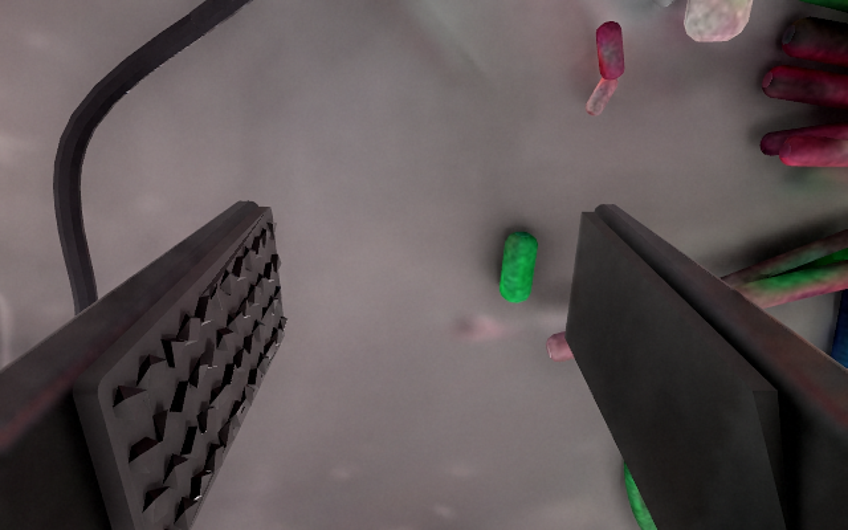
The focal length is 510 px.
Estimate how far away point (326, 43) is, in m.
0.128
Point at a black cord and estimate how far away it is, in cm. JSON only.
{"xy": [107, 98], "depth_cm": 8.4}
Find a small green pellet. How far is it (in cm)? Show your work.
Pixel: (513, 268)
Endpoints: (513, 302), (523, 232)
Size in pixels = sqrt((523 - 513)^2 + (302 - 232)^2) = 71 px
Real size ≈ 2.1 cm
Distance = focal length * real size / size in pixels = 510 * 2.1 / 71 = 15.1 cm
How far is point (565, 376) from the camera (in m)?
0.172
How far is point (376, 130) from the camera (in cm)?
13.7
